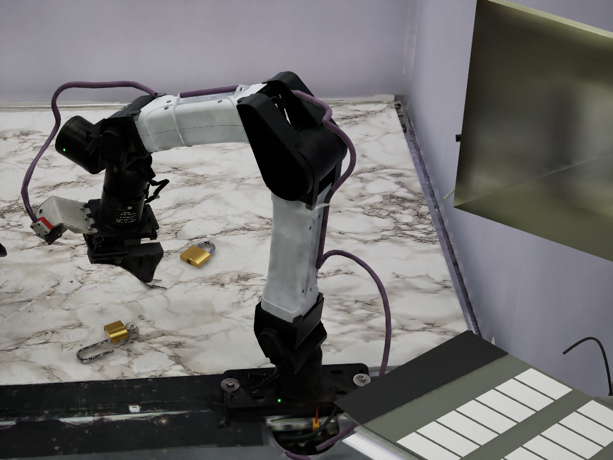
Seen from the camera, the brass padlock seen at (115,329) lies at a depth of 5.0 ft.
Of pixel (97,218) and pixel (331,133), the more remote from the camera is pixel (97,218).
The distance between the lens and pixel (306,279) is 4.3 ft.
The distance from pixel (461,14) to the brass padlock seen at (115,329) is 2.4 ft.
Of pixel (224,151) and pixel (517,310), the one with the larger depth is pixel (224,151).
